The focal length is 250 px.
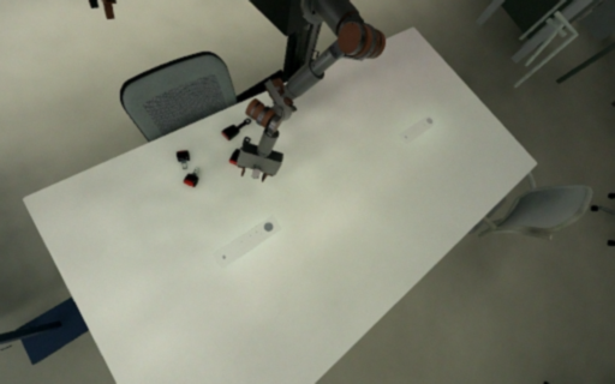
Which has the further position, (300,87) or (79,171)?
(79,171)

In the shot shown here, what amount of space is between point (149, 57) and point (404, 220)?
2.35 m

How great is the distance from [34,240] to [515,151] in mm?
3014

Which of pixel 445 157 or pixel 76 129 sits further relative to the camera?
pixel 76 129

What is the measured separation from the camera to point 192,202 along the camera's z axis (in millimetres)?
1068

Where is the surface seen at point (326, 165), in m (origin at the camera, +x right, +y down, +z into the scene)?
(0.093, -0.136, 1.254)

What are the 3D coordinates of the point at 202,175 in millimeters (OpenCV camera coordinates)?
(-468, -72, 1112)

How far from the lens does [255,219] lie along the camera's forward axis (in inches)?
43.27

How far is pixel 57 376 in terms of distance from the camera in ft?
4.45

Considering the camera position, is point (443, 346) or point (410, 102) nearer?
point (410, 102)

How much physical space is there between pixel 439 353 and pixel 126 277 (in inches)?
79.59

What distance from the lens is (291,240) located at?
110.1 centimetres

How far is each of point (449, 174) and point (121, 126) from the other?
225.2cm

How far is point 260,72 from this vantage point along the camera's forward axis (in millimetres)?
2255

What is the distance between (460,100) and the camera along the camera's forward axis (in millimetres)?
1595

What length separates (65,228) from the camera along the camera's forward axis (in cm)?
94.5

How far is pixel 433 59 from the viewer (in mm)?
1664
